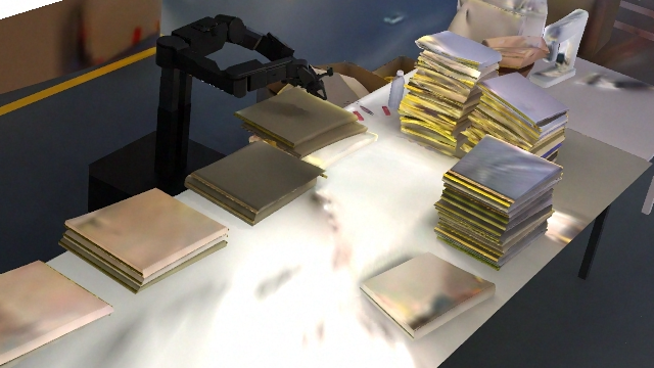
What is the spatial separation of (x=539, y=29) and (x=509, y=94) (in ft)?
3.603

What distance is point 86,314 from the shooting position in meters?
3.319

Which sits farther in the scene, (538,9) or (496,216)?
(538,9)

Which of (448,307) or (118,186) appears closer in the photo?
(448,307)

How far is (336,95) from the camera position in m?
5.471

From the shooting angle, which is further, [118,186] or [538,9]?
[538,9]

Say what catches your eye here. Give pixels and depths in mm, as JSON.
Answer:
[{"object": "flat beige-grey square", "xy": [425, 294], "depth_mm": 3669}]

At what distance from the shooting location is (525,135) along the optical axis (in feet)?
14.384

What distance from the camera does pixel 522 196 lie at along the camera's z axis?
3.860 metres

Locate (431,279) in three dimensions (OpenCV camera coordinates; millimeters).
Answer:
(369, 336, 3751)

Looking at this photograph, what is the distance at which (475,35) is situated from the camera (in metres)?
5.432

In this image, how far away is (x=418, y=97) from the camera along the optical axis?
180.65 inches

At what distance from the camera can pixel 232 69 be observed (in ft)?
14.295

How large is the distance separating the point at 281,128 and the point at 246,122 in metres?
0.161

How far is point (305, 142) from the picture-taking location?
4480mm

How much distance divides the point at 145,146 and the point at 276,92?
786 mm

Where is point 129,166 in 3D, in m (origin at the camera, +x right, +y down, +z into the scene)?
(-0.944, -0.085, 5.088)

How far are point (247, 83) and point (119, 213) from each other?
2.968 ft
